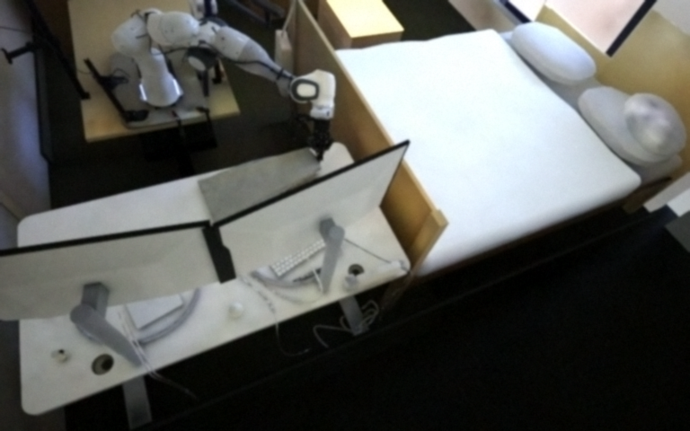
Question: Guess how far the monitor at (271, 227) is from the lens. (in metres) Reply in plain English.
Answer: Roughly 1.04 meters.

Question: Which of the two, the spot at pixel (275, 132) or the spot at pixel (122, 364), is further from the camera? Reply in plain English.
Answer: The spot at pixel (275, 132).

Question: Find the depth of the spot at pixel (567, 386). (in metres) Reply in plain English.
Answer: It's roughly 2.15 meters from the lens.

Question: How far from the camera would you say the spot at pixel (142, 417) is in metres? Reply in plain English.
Answer: Roughly 1.79 meters from the viewpoint.

